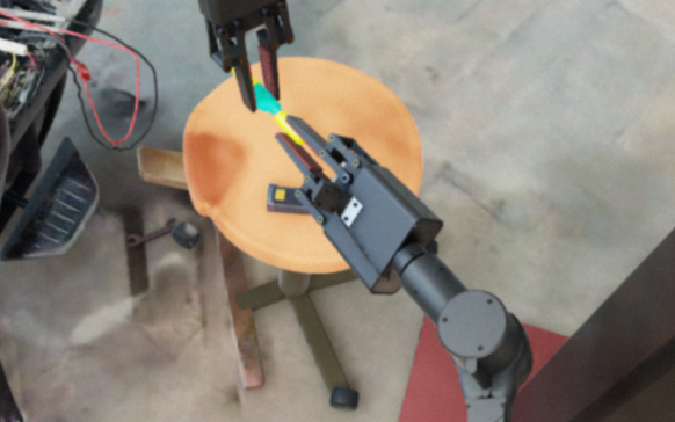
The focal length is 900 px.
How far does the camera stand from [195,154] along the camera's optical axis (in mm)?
1166

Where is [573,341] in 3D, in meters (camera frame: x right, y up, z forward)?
(0.300, -0.166, 1.144)

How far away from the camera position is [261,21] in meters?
0.976

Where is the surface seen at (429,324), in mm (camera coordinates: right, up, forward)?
(158, -194, 1547)

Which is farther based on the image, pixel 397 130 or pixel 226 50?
pixel 397 130

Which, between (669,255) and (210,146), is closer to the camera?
(669,255)

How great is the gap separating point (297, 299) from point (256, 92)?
1.844 feet

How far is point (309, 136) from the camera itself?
981mm

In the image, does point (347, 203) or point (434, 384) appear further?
point (434, 384)

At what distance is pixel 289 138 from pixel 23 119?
0.356 m

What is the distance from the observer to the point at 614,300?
102.0 cm

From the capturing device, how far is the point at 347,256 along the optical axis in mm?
912

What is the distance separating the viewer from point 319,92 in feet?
3.998

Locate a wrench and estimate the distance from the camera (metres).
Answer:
(137, 244), 1.586 metres

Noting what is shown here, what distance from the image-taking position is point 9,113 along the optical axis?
109.6cm

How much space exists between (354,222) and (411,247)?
71 mm

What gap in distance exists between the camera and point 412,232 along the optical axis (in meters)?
0.864

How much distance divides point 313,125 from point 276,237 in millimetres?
168
